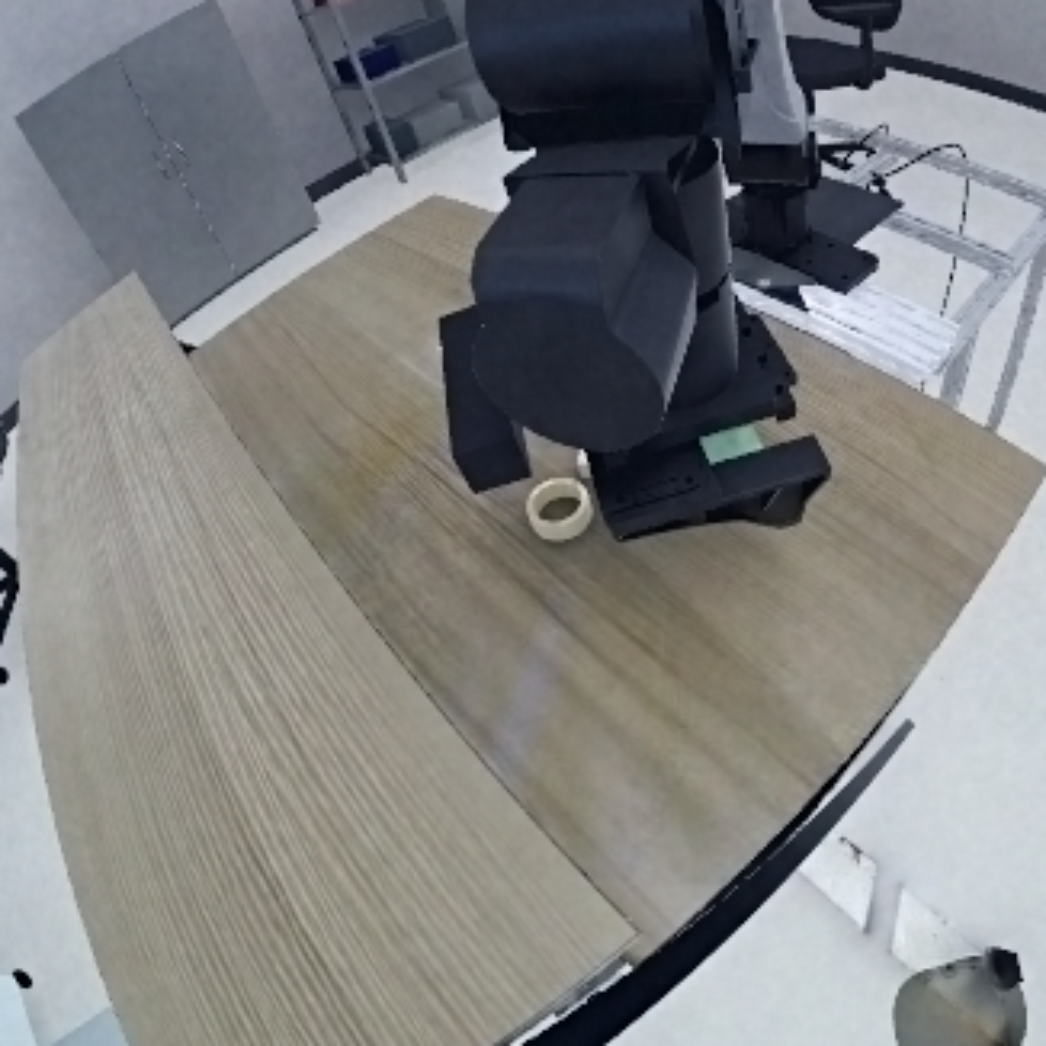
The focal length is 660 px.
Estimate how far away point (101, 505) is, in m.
0.355
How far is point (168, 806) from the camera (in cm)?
21.9
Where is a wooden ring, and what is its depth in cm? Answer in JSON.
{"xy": [563, 527], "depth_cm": 41.1}
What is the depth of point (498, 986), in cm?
15.9
